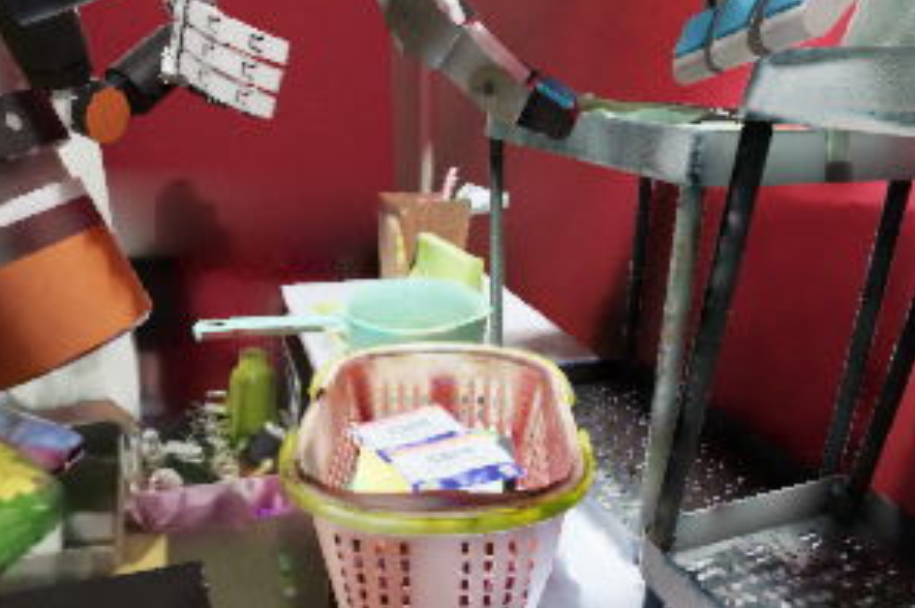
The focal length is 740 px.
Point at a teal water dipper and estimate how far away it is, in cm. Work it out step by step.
Pixel: (445, 302)
Opposite edges: (195, 328), (489, 307)
Size in pixels = √((489 − 195)² + (328 − 307)²) = 295 px
Actual size ≈ 28.9 cm
Distance from the camera = focal length × actual size / size in pixels = 740 × 28.9 / 295 = 72.5 cm
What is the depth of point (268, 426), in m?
1.994
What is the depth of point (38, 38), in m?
0.974
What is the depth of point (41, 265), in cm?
22.8
